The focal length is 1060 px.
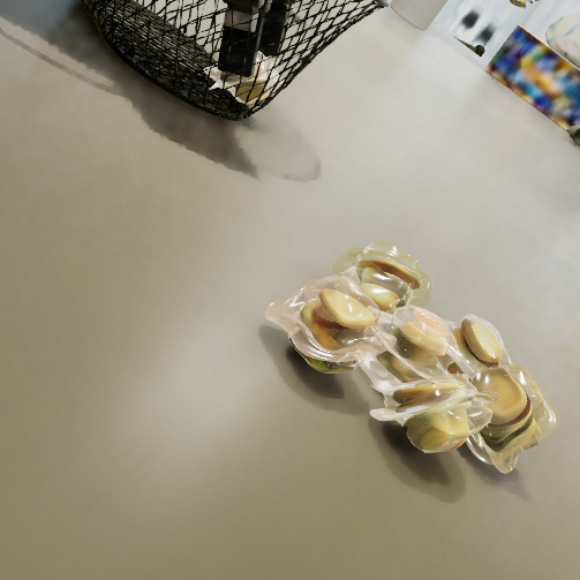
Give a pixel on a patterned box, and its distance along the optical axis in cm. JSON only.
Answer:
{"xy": [552, 75], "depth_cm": 197.7}

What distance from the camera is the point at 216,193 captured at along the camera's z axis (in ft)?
1.715

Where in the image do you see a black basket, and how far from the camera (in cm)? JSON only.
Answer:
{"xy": [90, 4], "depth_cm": 65.4}

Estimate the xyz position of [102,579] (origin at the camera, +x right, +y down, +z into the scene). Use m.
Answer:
(-0.045, 0.069, 0.249)

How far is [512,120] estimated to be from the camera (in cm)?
159.7

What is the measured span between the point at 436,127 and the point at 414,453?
2.424ft

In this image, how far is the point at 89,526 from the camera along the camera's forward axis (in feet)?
0.859

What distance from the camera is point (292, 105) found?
78.3 cm

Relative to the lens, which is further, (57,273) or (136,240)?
(136,240)

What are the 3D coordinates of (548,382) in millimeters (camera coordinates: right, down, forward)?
(147, 52, 601)

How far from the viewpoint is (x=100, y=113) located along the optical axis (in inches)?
20.32

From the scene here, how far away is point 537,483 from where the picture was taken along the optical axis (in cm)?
46.5

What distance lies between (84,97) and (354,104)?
17.68 inches

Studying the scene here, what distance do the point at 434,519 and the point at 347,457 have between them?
3.8 centimetres

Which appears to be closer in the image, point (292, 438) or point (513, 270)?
point (292, 438)

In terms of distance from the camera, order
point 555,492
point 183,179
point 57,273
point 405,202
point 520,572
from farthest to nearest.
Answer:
point 405,202 → point 183,179 → point 555,492 → point 520,572 → point 57,273

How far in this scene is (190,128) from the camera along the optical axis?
585 mm

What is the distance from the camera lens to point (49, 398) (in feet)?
0.971

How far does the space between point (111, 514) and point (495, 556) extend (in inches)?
6.66
